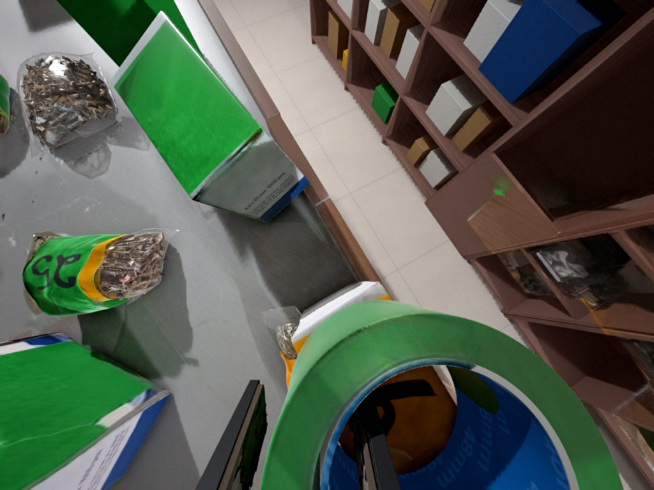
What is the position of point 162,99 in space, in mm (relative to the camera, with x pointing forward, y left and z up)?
(137, 118, 104)

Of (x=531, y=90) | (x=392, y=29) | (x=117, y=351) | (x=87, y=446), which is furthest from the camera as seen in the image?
(x=392, y=29)

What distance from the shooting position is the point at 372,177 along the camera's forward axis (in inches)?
53.15

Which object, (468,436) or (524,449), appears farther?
(468,436)

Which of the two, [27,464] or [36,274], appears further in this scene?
[36,274]

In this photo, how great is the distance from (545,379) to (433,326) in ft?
0.123

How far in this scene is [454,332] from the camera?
0.210 feet

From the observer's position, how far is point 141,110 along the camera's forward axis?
0.142 m

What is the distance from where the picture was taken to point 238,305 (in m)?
0.203

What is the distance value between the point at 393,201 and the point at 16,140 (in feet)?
4.516

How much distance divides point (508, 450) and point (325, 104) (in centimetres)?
183.4

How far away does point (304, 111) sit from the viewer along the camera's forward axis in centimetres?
146.5

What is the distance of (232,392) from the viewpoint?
186mm

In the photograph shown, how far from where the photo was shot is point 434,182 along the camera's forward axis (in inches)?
48.56

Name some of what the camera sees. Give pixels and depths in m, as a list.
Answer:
- green box (229, 139): 0.122 m

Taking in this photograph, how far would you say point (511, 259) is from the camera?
112.4 centimetres

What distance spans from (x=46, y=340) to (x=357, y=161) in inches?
57.58

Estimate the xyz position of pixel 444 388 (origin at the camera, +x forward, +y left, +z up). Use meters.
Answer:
(0.104, -0.064, -0.079)
